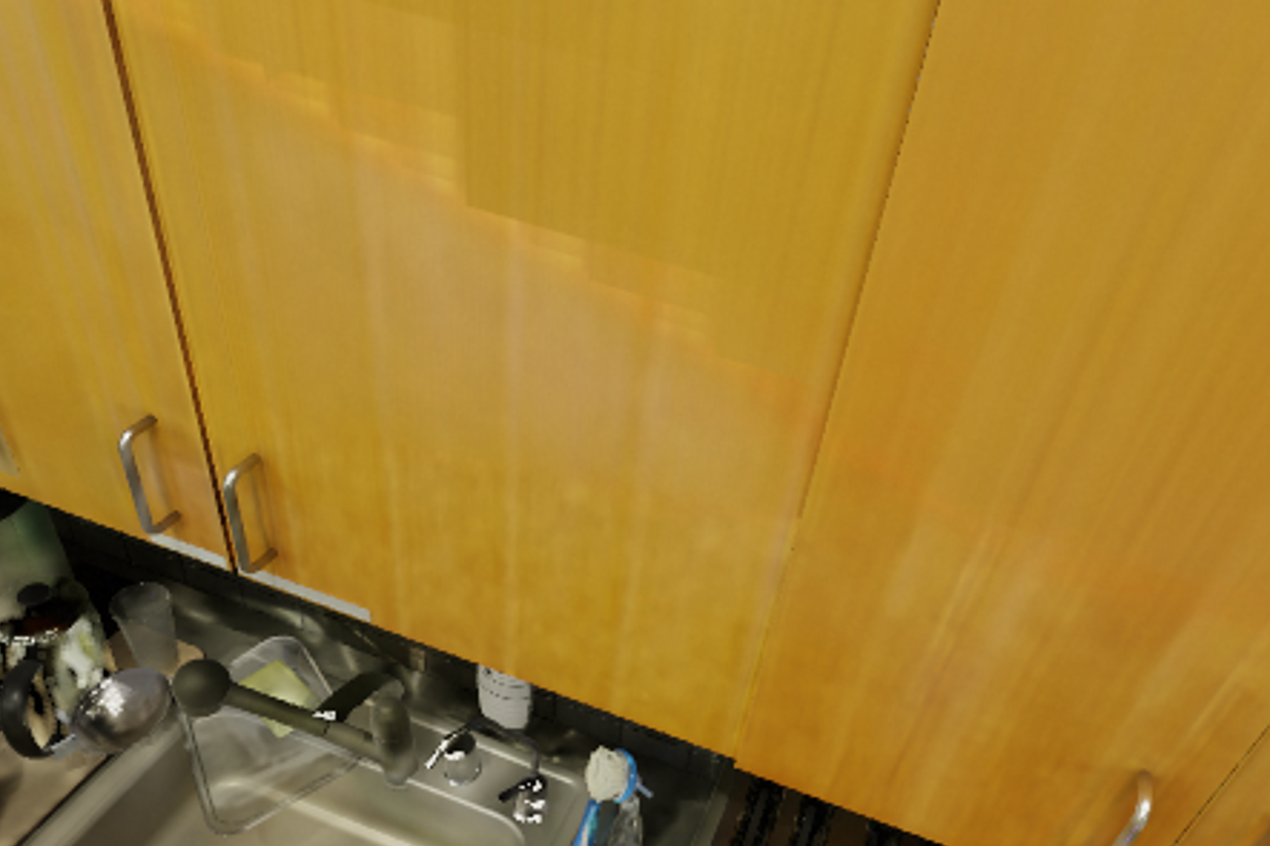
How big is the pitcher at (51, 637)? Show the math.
Real size ≈ 19.9 cm
Endpoints: (45, 576), (61, 739)
Size in the image = sqrt((61 - 45)^2 + (739 - 576)^2) = 164 px
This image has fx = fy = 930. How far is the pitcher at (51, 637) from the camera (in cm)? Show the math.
Depth = focal length * real size / size in the image = 930 * 19.9 / 164 = 112.8 cm
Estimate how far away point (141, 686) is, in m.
1.13
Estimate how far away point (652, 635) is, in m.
0.69
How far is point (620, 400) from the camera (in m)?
0.58
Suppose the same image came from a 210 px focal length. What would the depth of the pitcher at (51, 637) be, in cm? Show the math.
Depth = focal length * real size / size in the image = 210 * 19.9 / 164 = 25.5 cm
